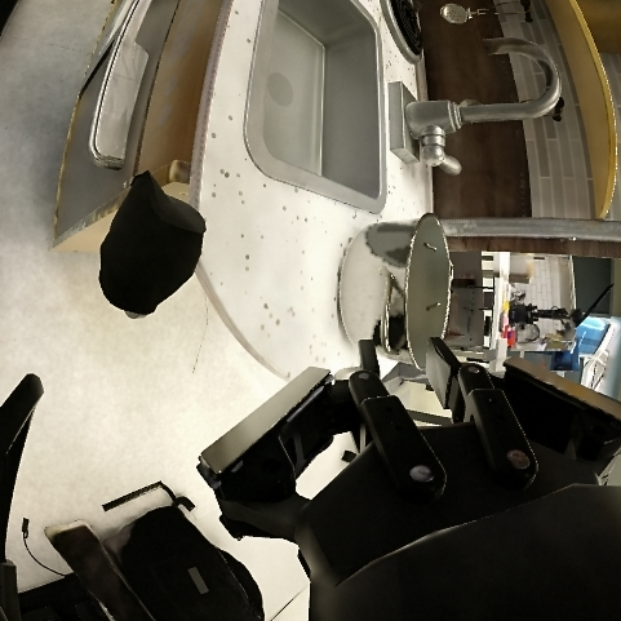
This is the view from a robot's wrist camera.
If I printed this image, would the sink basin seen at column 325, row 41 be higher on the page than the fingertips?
Yes.
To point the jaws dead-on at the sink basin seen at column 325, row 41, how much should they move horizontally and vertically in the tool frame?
4.6 cm to the left, 29.0 cm up.
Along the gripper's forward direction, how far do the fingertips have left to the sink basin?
23.1 cm.
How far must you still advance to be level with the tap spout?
14.6 cm.
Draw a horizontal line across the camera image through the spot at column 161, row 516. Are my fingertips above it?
Yes.
